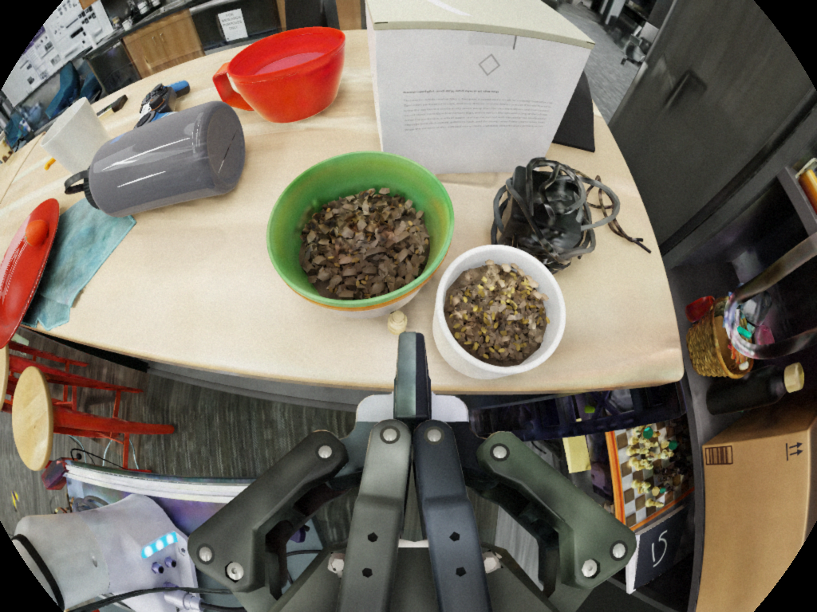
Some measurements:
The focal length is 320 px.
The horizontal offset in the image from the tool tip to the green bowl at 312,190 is 7.2 cm to the left.
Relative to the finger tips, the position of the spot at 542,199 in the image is higher.
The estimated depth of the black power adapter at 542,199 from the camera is 20.2 cm.
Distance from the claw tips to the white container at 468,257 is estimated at 8.7 cm.
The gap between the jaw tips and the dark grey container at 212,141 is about 25.5 cm.
